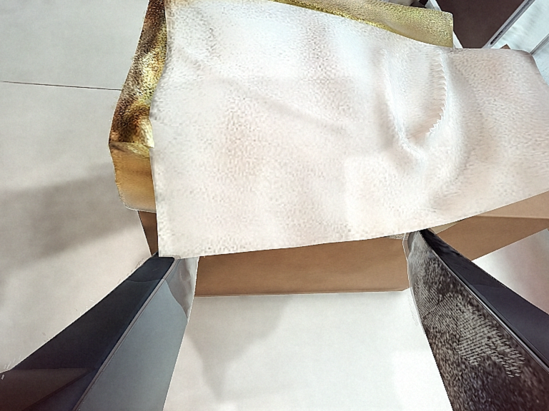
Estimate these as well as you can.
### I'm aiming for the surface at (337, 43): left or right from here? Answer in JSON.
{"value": "right"}

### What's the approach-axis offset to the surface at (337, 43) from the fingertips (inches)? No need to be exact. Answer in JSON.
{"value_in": 1}

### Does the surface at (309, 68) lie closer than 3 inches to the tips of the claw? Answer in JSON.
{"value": true}

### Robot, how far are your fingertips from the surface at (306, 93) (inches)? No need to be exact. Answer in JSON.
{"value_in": 2}

